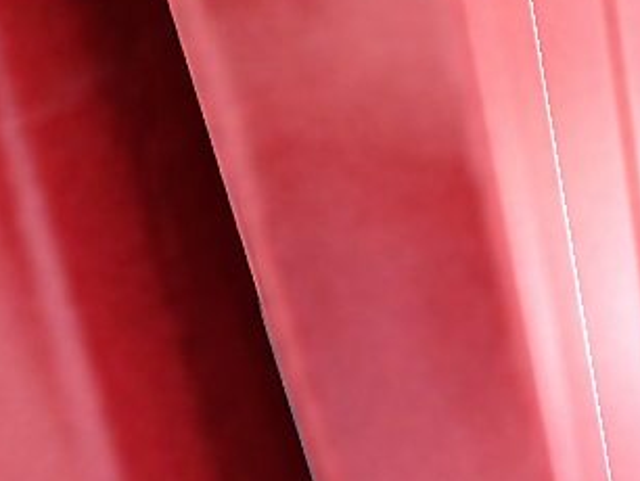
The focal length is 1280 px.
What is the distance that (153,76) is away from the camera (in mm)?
199

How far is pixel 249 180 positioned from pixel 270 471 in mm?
75

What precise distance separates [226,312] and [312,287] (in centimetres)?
3.9

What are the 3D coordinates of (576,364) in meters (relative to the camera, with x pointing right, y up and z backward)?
(0.042, -0.020, -0.206)

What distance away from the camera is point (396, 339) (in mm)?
187

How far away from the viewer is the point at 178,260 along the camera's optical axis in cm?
20.6

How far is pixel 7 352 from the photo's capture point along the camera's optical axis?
18.0cm

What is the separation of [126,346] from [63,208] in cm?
2.5

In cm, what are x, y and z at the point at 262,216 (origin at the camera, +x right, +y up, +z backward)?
(-0.8, 0.3, -17.6)

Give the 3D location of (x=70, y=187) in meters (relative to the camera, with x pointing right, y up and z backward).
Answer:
(-0.036, 0.008, -0.185)

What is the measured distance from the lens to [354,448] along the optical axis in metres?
0.19

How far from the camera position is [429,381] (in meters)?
0.19

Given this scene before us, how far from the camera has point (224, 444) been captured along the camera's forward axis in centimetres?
21.9

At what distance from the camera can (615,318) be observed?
0.912ft

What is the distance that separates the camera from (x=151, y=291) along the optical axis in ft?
0.66
